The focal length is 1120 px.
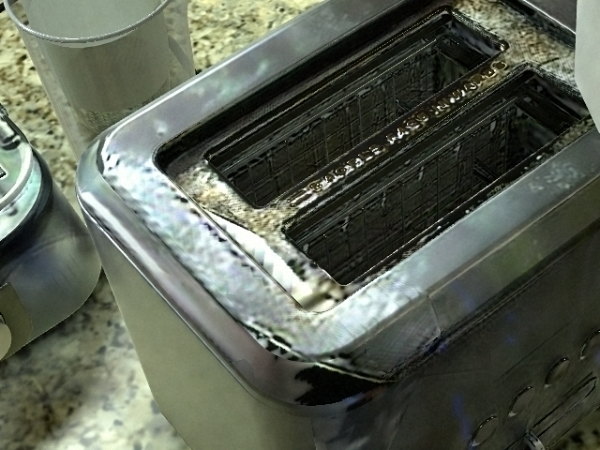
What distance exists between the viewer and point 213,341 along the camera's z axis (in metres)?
0.427

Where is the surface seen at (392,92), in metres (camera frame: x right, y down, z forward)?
(0.046, -0.066, 0.562)

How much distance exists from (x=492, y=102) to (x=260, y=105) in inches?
4.21

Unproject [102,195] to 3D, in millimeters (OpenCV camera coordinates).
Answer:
(-83, -12, 474)

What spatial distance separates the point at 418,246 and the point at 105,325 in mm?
281

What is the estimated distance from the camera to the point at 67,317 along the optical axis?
65.4 centimetres

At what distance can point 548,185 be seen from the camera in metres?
0.450

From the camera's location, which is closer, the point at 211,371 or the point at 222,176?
the point at 211,371

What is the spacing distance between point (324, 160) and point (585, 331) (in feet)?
0.493

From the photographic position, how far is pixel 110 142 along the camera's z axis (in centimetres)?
48.7

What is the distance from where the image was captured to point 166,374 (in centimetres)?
53.4

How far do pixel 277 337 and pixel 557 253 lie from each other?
0.116m

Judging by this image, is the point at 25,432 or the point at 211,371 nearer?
the point at 211,371

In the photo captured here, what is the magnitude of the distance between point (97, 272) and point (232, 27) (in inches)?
9.91

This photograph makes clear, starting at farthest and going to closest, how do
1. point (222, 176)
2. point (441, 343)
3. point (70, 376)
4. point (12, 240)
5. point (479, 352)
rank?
point (70, 376)
point (12, 240)
point (222, 176)
point (479, 352)
point (441, 343)

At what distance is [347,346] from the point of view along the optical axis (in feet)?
1.337

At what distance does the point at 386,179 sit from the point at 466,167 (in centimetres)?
5.7

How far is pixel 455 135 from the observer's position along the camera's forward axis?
1.652 ft

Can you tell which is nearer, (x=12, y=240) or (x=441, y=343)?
(x=441, y=343)

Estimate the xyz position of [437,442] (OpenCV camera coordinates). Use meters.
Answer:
(0.058, 0.092, 0.476)

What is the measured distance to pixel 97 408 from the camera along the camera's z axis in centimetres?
63.6

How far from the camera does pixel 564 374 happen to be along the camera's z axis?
1.728 feet

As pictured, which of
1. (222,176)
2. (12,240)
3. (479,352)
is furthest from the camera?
(12,240)
